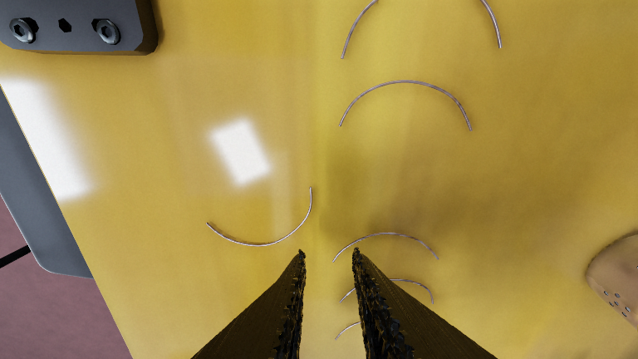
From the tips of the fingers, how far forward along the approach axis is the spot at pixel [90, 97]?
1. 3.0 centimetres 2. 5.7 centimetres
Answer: 1
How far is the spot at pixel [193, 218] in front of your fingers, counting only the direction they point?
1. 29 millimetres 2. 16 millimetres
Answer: 1
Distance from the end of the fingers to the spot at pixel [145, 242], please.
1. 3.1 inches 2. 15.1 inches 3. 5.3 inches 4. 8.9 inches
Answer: 3
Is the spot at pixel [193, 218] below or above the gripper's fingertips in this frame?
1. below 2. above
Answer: 2
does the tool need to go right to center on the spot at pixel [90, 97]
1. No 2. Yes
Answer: 1
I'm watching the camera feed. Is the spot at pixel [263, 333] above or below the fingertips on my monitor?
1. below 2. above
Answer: 1
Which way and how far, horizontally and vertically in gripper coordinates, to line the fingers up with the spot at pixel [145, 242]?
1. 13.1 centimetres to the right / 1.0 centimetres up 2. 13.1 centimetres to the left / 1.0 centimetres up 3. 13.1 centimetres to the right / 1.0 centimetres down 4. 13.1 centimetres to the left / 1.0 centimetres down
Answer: 4
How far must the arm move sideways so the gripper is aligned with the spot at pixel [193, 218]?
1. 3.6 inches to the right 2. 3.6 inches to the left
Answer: 2
